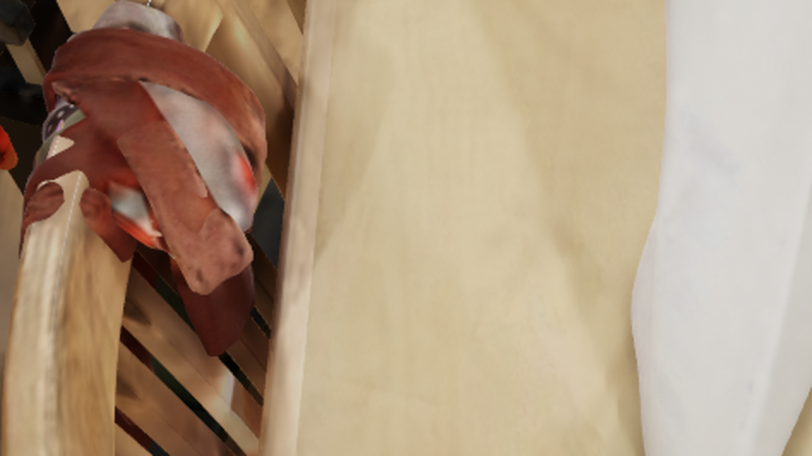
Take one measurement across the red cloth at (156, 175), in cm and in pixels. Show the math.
Actual span ≈ 11.2 cm
Opposite edges: (36, 155), (256, 193)
Apparent span = √((256 - 36)² + (193 - 155)²) = 223 px
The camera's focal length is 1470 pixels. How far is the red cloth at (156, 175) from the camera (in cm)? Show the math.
Distance from the camera = focal length · actual span / apparent span = 1470 · 11.2 / 223 = 73.8 cm
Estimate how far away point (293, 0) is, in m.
1.055
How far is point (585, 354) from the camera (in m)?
0.780
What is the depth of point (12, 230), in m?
1.738
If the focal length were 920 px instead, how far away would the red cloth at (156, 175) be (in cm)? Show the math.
Distance from the camera = focal length · actual span / apparent span = 920 · 11.2 / 223 = 46.2 cm
